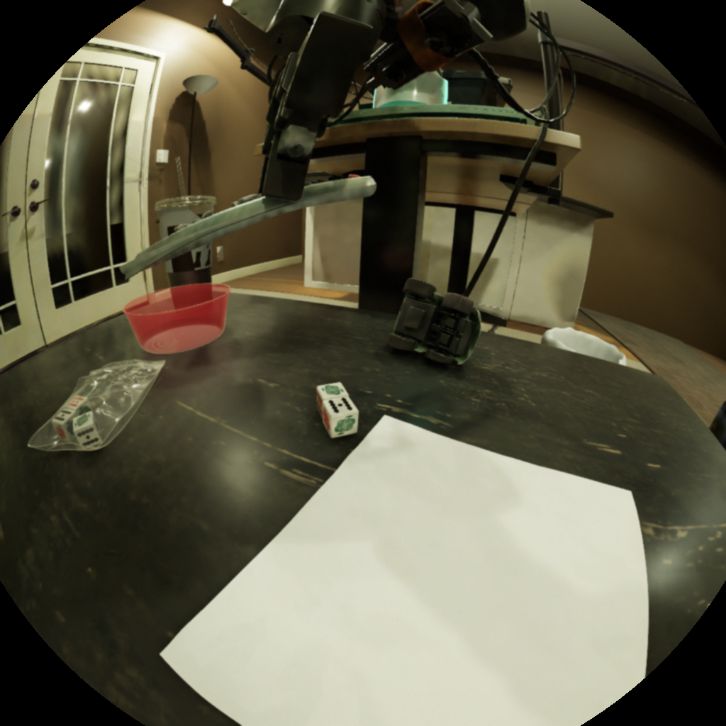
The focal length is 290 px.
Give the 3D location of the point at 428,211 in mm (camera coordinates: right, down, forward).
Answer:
(448, -1035, 1776)

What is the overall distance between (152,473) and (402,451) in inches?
5.25

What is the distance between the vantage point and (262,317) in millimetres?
339

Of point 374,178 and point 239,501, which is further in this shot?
point 374,178

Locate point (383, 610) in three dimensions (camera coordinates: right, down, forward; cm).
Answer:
(0.7, 8.2, 7.3)

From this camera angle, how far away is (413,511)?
11.2 centimetres

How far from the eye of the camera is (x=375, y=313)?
373 mm

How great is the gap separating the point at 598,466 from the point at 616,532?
5.4cm

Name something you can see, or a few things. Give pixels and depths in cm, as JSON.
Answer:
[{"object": "power cord", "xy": [535, 148], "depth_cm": 27.2}, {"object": "red bowl", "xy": [161, 310], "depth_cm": 28.1}, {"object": "silver remote", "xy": [189, 239], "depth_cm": 13.1}, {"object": "toy car", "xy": [446, 337], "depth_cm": 23.8}, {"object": "white die", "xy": [337, 415], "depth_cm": 14.9}, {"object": "clear plastic bag", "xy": [98, 391], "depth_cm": 13.8}]

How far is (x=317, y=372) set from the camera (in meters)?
0.224

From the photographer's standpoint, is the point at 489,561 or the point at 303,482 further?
the point at 303,482

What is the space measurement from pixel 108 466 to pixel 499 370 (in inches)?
11.82

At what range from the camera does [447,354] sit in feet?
0.807

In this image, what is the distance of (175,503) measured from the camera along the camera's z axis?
0.104 meters

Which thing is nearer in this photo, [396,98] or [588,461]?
[588,461]

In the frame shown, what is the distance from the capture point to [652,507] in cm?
9.4

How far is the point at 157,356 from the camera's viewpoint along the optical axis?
9.04 inches

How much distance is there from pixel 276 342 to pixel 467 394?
18.0 centimetres
